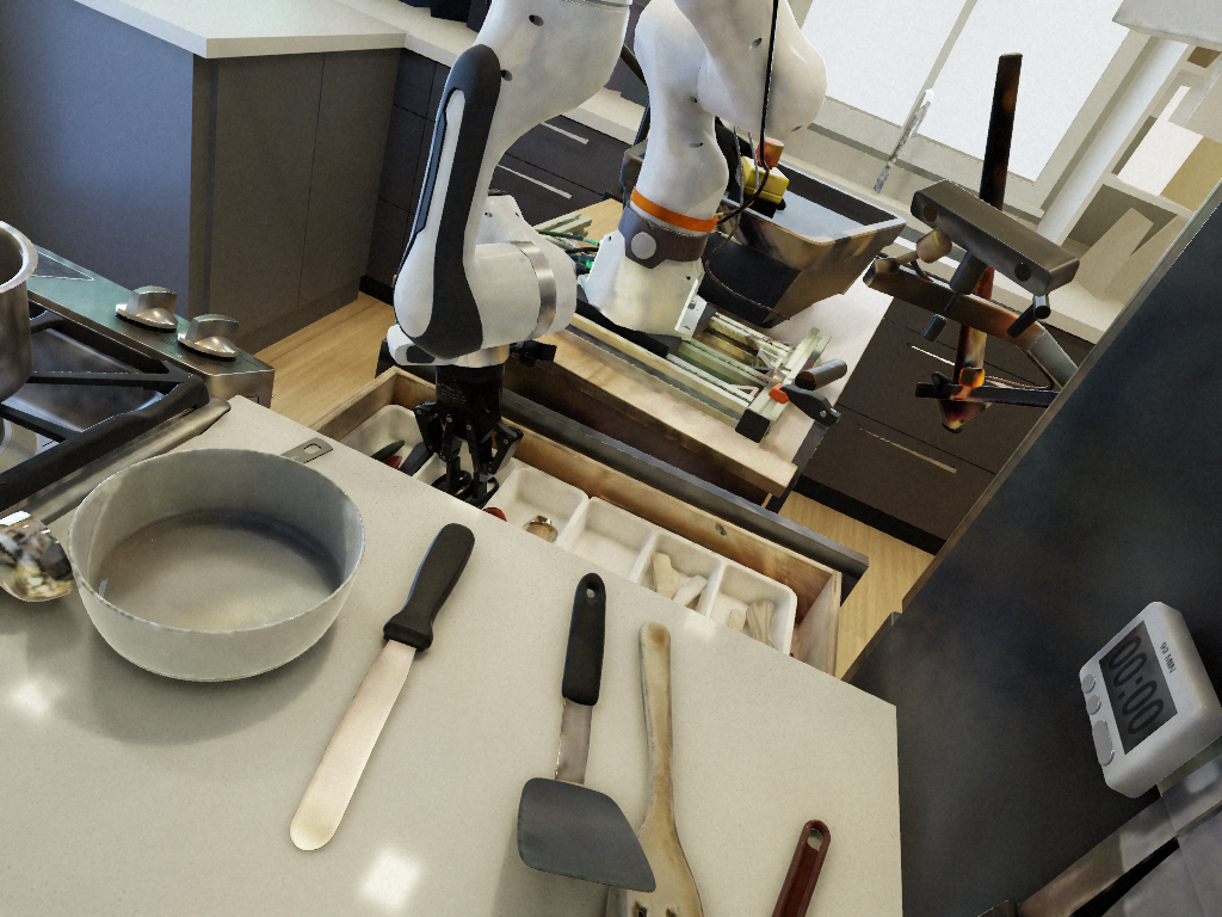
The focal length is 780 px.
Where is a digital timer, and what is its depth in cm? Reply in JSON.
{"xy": [1131, 679], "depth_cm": 37.7}
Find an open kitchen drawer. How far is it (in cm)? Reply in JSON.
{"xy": [603, 461], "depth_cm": 97.3}
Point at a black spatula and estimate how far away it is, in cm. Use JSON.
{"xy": [593, 828], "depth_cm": 46.7}
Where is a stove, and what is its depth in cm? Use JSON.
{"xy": [39, 477], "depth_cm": 54.4}
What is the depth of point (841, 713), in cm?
66.1
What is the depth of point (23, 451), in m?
0.636
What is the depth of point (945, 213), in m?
0.785
